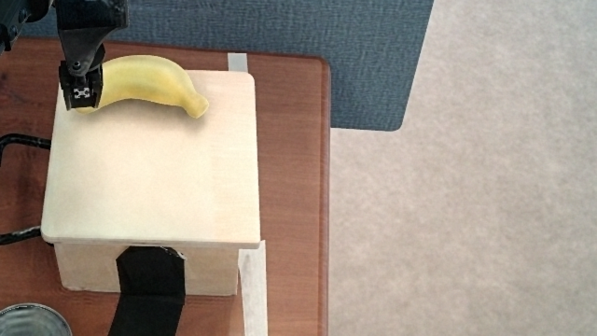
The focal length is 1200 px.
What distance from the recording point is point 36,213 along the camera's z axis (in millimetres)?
951

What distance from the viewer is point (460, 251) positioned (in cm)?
173.1

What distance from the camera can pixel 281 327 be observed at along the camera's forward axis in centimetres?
91.3

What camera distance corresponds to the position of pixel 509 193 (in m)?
1.79

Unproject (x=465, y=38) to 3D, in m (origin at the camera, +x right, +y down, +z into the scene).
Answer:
(0.271, -0.211, 1.953)

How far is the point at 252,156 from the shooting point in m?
0.87

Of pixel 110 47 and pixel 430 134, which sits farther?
pixel 430 134

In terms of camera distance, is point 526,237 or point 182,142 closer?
point 182,142

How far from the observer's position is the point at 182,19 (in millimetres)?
1030

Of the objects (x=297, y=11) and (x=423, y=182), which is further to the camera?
(x=423, y=182)

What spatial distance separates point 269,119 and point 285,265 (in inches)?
5.58

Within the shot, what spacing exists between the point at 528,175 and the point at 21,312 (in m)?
1.11

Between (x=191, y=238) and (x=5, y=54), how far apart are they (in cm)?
30.7

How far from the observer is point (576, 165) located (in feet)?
6.01

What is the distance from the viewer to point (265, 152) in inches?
39.38

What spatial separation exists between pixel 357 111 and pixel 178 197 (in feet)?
1.08

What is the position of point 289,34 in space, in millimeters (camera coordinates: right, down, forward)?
(-8, -117, 1044)

